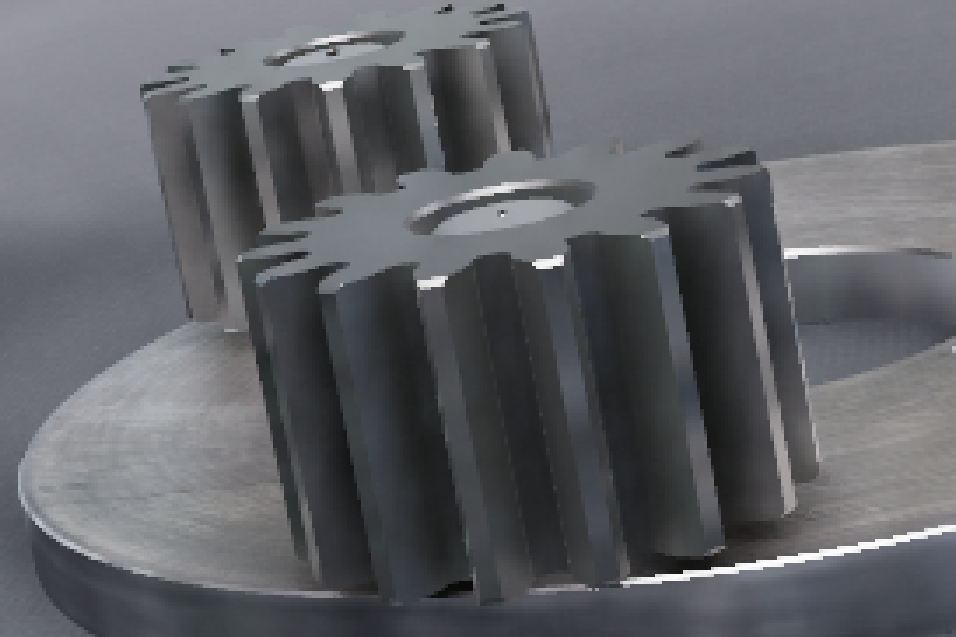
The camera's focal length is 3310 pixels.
Test: the gear at 611,334 width greater than 80 millimetres? Return a boolean.
False
